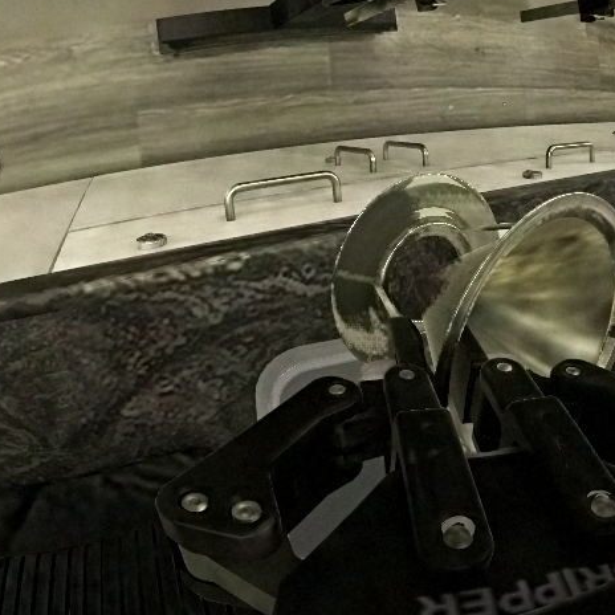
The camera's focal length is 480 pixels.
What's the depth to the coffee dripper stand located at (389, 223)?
20.3 cm
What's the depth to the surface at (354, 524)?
8.0 cm
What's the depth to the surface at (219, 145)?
107.5 cm
